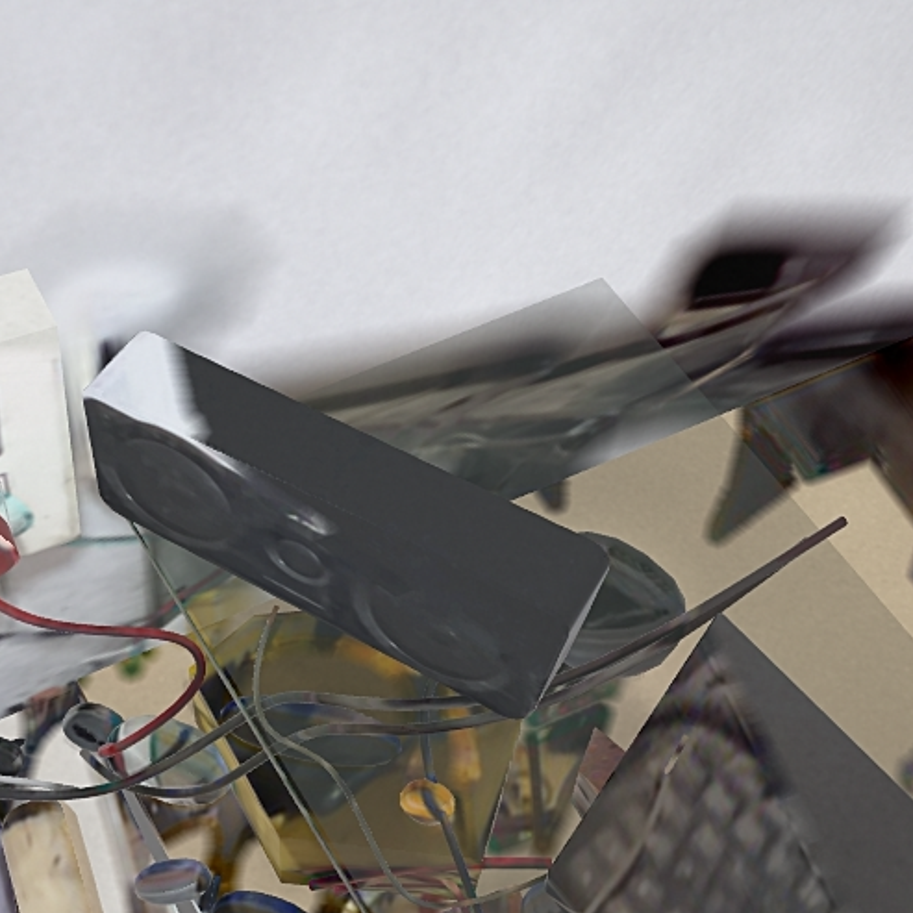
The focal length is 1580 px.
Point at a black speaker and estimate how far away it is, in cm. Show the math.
Location: (232, 499)
Edges: (81, 395), (573, 641)
Apparent span = √((573 − 81)² + (641 − 395)²) = 550 px
Real span ≈ 27.1 cm
Depth = focal length × real span ÷ apparent span = 1580 × 27.1 ÷ 550 = 77.9 cm
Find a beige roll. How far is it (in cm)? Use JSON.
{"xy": [56, 897], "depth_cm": 94.0}
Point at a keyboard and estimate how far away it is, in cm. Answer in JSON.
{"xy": [693, 880], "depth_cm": 75.1}
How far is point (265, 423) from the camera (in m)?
0.762
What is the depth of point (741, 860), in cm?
76.0
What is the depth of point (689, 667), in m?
0.818
